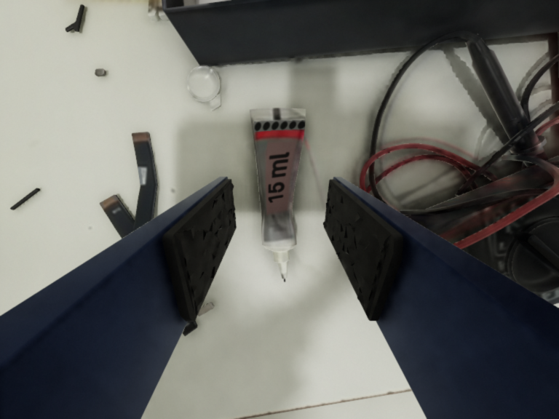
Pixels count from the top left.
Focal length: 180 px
**Still short of the small clear disc located at (210, 86) after the jaws advance 0.028 m straight ahead? (yes/no)**
Yes.

**How far does the grey glue tube located at (272, 153) sit from the gripper fingertips?**
Approximately 0.035 m.

**Which way and how far, horizontally and vertically, to line the fingers up with the spot at pixel (347, 298)?**
Right by 0.044 m, down by 0.068 m.

**How far is the small clear disc located at (210, 86) displaced sideways from the gripper fingers?**
Left by 0.042 m.

**Compute the up-down displacement of the small clear disc located at (210, 86) from the gripper's pointing axis in the gripper's own frame.**
Up by 0.058 m.

**the move, not forward, that aims the claw at the spot at pixel (6, 102)?**
Left by 0.168 m, up by 0.049 m.

**How big a vertical shift, in the gripper's own frame, aims the gripper at the spot at pixel (41, 182)?**
Up by 0.003 m.

